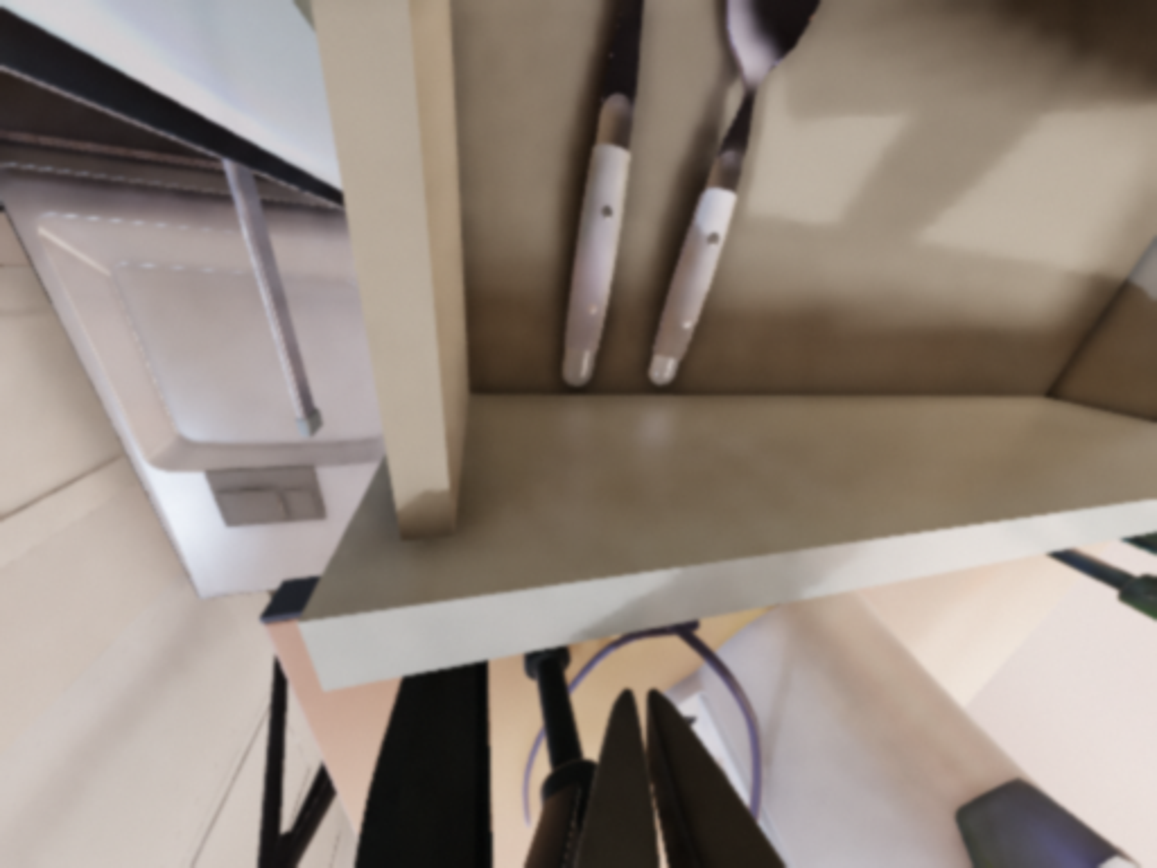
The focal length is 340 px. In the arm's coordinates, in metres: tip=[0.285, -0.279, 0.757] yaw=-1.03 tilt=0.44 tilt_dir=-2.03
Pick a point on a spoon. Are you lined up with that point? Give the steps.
Spoon: pixel (771, 23)
Where the gripper would land: (498, 310)
Gap right in the picture ≈ 0.084 m
Gap up in the picture ≈ 0.172 m
Picture right, in the arm's axes = (cos(yaw), sin(yaw)) = (cos(-1.03), sin(-1.03)) = (0.515, -0.857)
Picture up, in the arm's axes = (-sin(yaw), cos(yaw)) = (0.857, 0.515)
Move = gap right × picture right + gap up × picture up = 0.084 × (0.515, -0.857) + 0.172 × (0.857, 0.515) = (0.191, 0.017) m
Target = tip + move = (0.285, -0.279) + (0.191, 0.017) = (0.476, -0.262) m
Distance to move = √(0.191² + 0.017²) = 0.192 m
Lined up (within 0.02 m)? 0.192 ≥ 0.02, so no
